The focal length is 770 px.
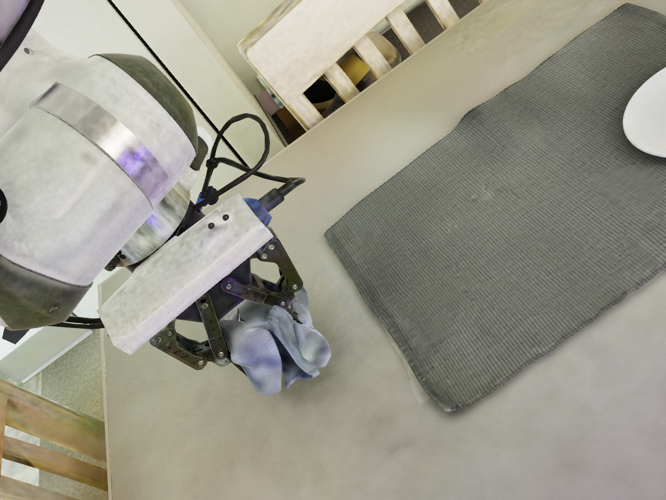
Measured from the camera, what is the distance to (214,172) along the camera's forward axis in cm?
240.9

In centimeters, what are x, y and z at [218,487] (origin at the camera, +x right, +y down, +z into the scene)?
(-10.5, 21.9, 70.8)

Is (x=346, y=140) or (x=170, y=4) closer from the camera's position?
(x=346, y=140)

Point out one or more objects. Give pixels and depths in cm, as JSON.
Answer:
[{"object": "dark table mat", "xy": [492, 262], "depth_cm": 70.5}]

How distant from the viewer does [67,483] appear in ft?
6.93

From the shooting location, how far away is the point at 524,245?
2.288 ft

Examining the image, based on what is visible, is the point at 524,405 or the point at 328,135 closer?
the point at 524,405

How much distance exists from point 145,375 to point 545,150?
50.8 centimetres

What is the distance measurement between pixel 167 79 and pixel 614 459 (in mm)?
389

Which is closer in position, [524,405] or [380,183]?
[524,405]

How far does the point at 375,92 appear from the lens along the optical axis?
1.03 meters

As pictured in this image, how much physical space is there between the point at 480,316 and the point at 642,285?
0.446ft

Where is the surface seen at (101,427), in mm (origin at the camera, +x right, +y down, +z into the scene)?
(-302, 231, 1005)

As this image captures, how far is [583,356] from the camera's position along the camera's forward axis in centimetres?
59.2

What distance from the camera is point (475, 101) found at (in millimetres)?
894

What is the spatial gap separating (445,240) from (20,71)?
0.43 meters

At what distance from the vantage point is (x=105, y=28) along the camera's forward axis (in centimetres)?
209.8

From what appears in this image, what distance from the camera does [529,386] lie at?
23.63 inches
